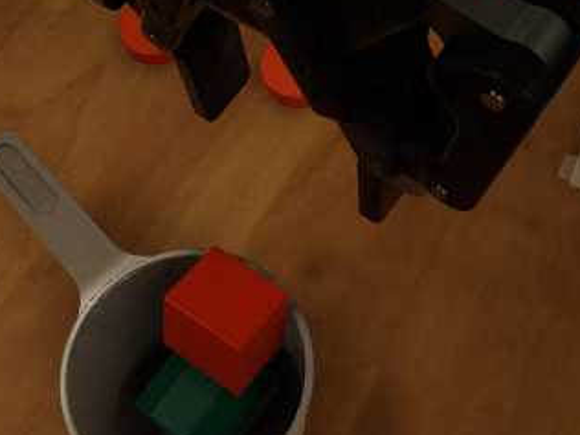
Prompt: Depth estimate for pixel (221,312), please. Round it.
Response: Approx. 29 cm.

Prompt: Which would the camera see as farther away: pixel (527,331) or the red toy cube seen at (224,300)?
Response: Pixel (527,331).

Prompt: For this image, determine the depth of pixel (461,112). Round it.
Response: Approx. 17 cm.

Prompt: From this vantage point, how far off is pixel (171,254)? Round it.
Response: Approx. 31 cm.

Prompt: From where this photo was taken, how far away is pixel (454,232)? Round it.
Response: Approx. 37 cm.

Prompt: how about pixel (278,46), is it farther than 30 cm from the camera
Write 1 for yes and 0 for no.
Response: 0

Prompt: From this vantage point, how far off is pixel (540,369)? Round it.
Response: Approx. 34 cm.

